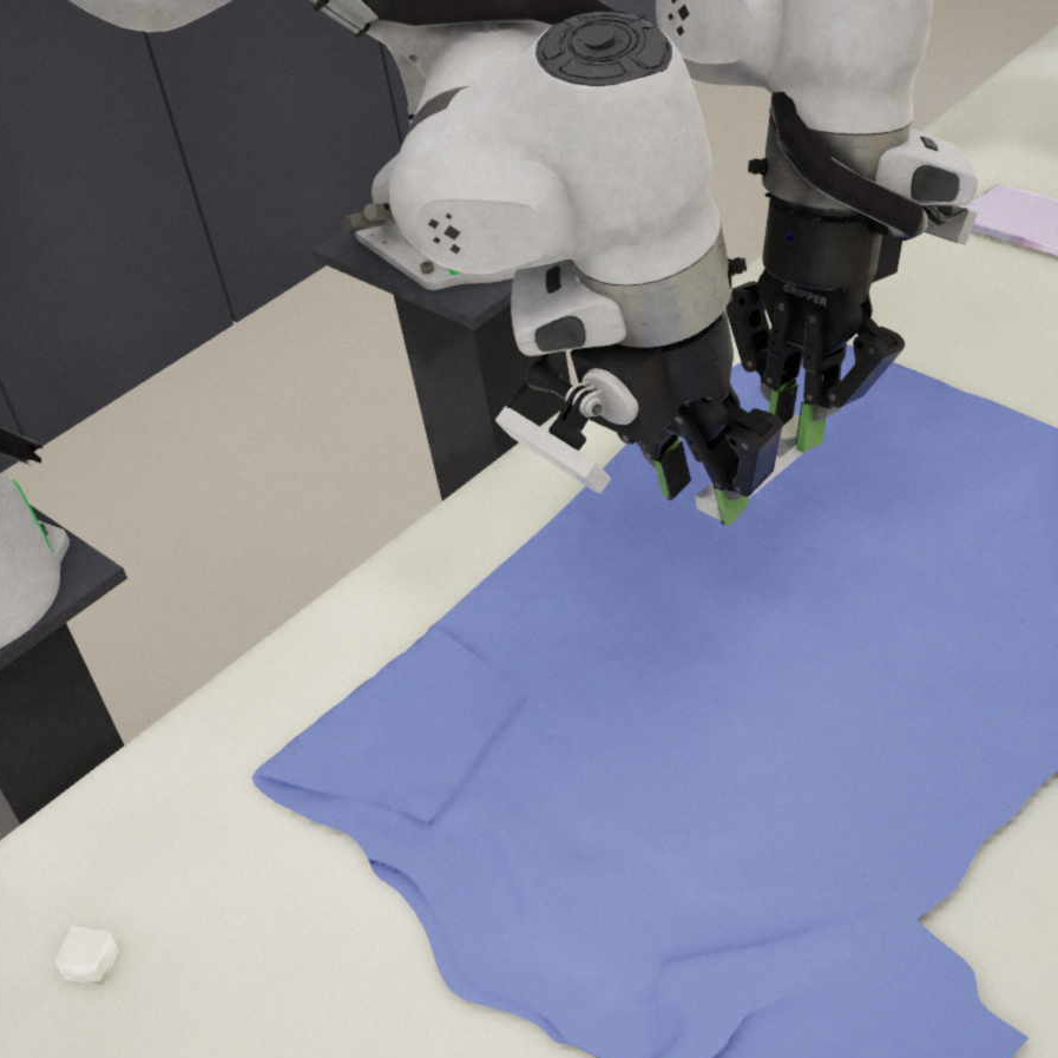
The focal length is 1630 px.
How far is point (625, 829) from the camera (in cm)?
107.0
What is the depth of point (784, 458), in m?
1.135
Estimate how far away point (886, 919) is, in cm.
98.2
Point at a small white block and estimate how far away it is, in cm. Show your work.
Pixel: (90, 947)
Opposite edges: (59, 951), (114, 960)
Size in pixels = √((114 − 59)² + (960 − 951)²) = 56 px
Real size ≈ 3.6 cm
Depth = focal length × real size / size in pixels = 1630 × 3.6 / 56 = 104.8 cm
